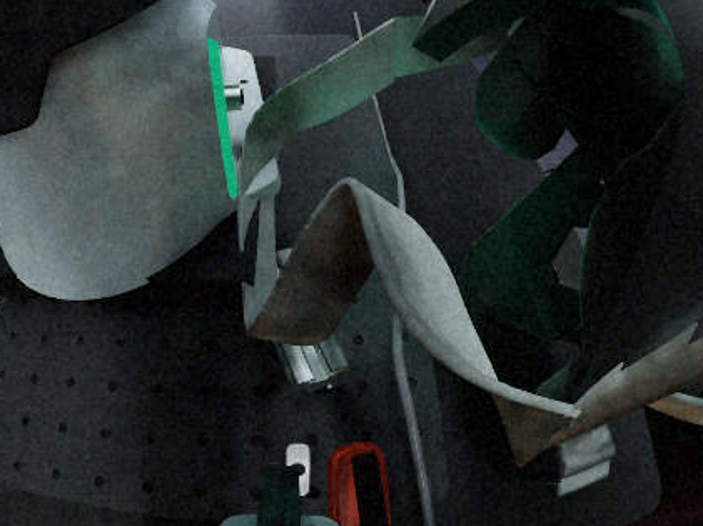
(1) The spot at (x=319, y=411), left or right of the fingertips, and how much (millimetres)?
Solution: Right: 16 mm.
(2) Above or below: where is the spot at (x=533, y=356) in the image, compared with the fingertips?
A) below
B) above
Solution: B
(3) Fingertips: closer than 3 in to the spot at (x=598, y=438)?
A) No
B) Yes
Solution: A
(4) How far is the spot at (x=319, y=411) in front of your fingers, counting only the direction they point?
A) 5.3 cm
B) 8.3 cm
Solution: A
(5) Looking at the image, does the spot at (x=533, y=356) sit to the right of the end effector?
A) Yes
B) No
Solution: A
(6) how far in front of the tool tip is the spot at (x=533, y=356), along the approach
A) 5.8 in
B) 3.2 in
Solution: B
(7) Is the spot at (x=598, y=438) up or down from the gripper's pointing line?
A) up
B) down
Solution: B
